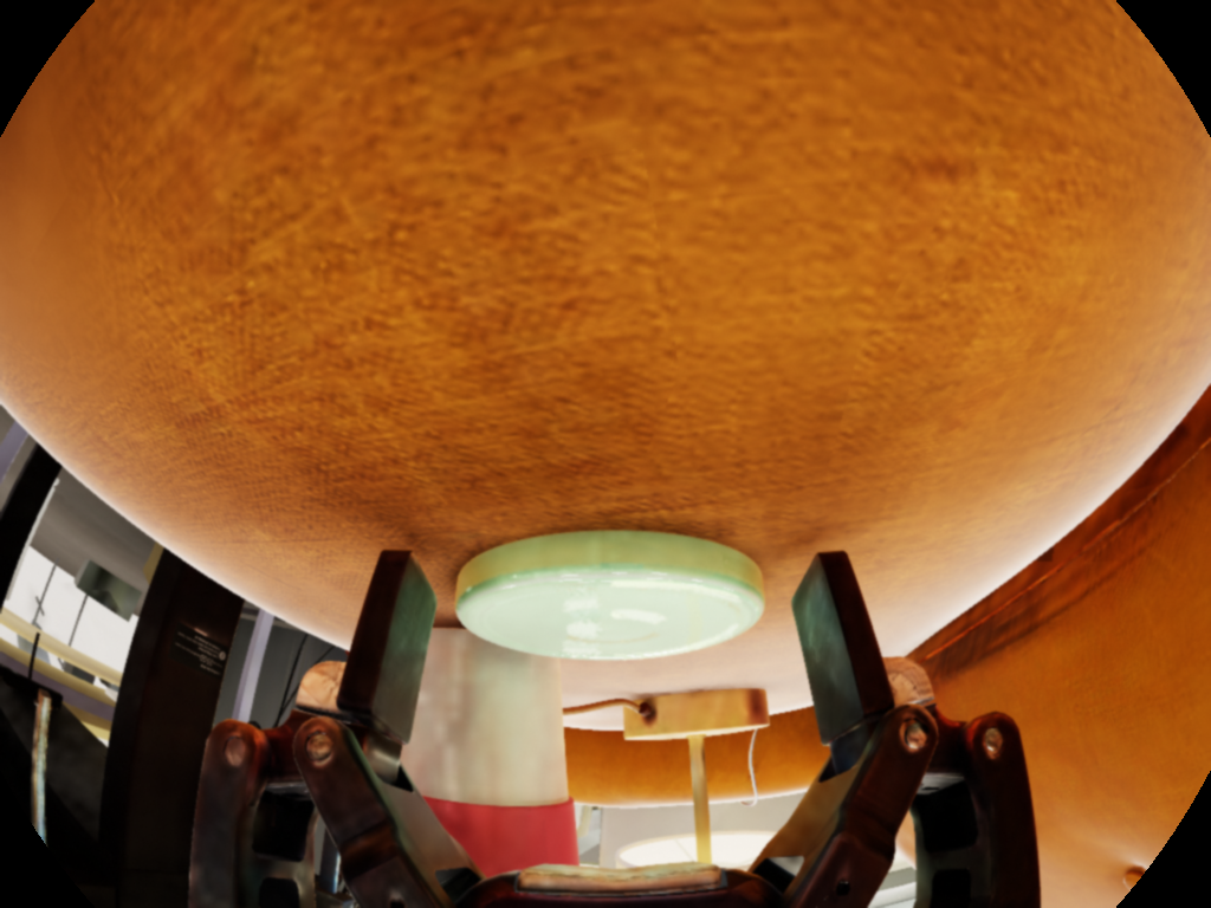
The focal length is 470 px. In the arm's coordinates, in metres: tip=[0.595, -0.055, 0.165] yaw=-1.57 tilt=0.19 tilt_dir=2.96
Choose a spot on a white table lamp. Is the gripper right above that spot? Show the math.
White table lamp: pixel (742, 706)
Going straight down, the gripper lands at: (621, 239)
Offset right in the picture ≈ 0.098 m
Offset up in the picture ≈ -0.254 m
Picture right, in the arm's axes = (cos(yaw), sin(yaw)) = (cos(-1.57), sin(-1.57)) = (0.001, -1.000)
Picture up, in the arm's axes = (-sin(yaw), cos(yaw)) = (1.000, 0.001)
Move = offset right × picture right + offset up × picture up = 0.098 × (0.001, -1.000) + (-0.254) × (1.000, 0.001) = (-0.254, -0.098) m
New position = tip + move = (0.595, -0.055) + (-0.254, -0.098) = (0.341, -0.153) m
Distance to move = √((-0.254)² + (-0.098)²) = 0.272 m
Lined up (within 0.02 m)? 0.272 ≥ 0.02, so no
